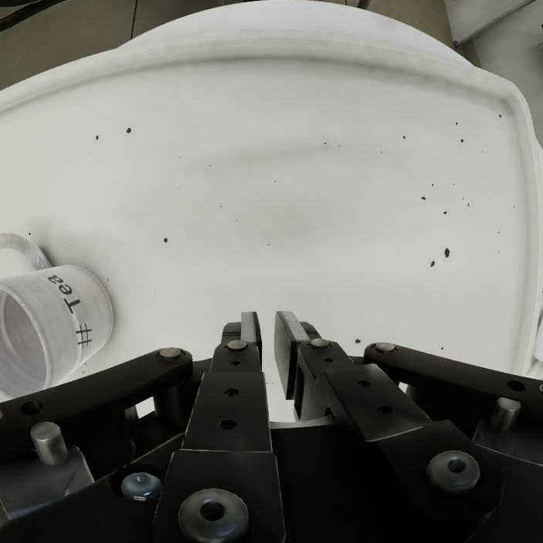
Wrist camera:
Vertically, in the tool's frame, how far is it from the tool tip's line to the spot at (x=192, y=149)? Tell me briefly.
Nudge it 4.3 inches up.

Is the spot at (x=331, y=85) sitting left or right of the fingertips? Tell me briefly.
The answer is right.

How far is the fingertip position from the spot at (x=529, y=164)? Tell me briefly.
14.0 inches in a straight line.

Whether the spot at (x=192, y=149) is to the gripper's right.
No.

What is the depth gap between the gripper fingertips and the spot at (x=192, y=149), along the approach direction only? Tell me briefly.
About 4.0 inches along the axis.

Estimate how much forward motion is left before the fingertips come level with the spot at (x=331, y=85). Tell me briefly.
Close to 4.1 inches.

